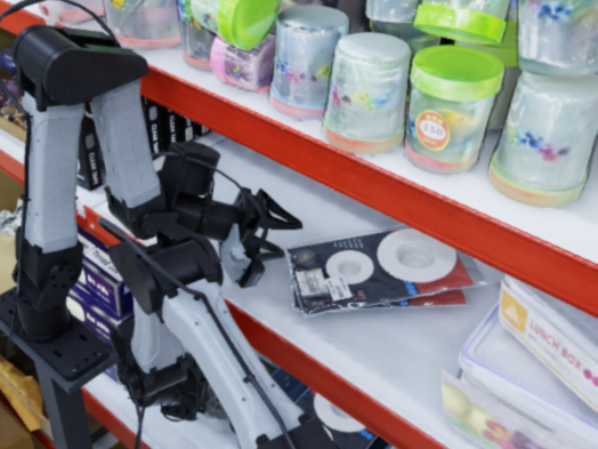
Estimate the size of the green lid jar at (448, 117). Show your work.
Real size ≈ 13.0 cm
Edges: (438, 174), (462, 45)
Apparent size = √((462 − 438)² + (174 − 45)²) = 131 px
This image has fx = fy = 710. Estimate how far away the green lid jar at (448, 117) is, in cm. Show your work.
Distance from the camera = focal length × real size / apparent size = 710 × 13.0 / 131 = 70.5 cm
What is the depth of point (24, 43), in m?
0.78
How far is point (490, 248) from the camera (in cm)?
64.5
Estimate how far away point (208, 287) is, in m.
0.77
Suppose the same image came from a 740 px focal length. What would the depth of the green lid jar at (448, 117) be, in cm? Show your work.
Distance from the camera = focal length × real size / apparent size = 740 × 13.0 / 131 = 73.4 cm
